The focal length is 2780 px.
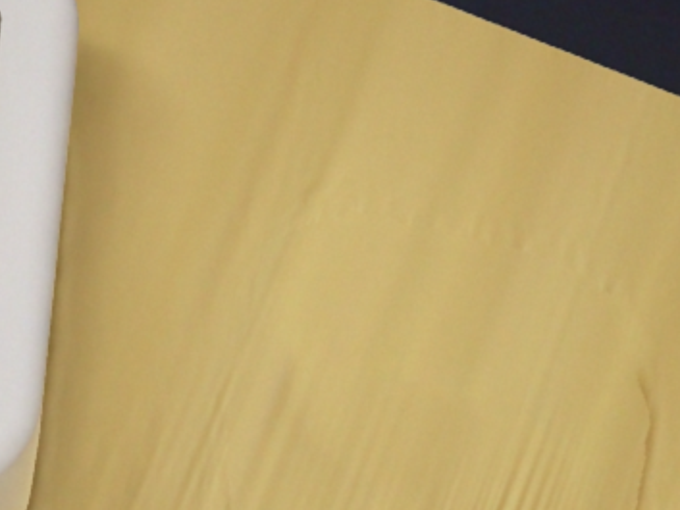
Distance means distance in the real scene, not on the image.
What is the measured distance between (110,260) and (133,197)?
0.03 m

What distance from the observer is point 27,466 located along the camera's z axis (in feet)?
3.13

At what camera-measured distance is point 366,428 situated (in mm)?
1100

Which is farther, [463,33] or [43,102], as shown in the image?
[463,33]

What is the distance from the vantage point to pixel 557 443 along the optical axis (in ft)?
3.63

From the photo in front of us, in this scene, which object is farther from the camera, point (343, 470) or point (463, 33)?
point (463, 33)

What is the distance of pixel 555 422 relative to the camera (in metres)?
1.11

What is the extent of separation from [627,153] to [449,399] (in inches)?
5.27

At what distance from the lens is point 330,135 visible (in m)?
1.14

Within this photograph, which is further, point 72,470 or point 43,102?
point 72,470

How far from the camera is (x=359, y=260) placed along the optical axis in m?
1.12

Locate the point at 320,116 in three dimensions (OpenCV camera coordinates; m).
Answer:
(-0.008, -0.057, 1.144)

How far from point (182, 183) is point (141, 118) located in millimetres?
33

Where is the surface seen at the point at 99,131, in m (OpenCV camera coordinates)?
(-0.098, -0.050, 1.130)

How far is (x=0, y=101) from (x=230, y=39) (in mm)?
212

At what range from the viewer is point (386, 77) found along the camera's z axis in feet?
3.79

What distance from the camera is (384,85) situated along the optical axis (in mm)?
1152

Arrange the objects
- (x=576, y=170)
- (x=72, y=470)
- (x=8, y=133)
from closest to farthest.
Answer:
(x=8, y=133) < (x=72, y=470) < (x=576, y=170)

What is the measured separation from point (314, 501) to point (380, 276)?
99 millimetres

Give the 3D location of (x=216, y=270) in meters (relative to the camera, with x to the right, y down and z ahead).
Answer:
(-0.049, 0.006, 1.115)

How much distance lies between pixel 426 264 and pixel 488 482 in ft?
0.31

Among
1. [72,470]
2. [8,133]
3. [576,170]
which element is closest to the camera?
[8,133]

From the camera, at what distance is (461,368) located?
1.11 meters
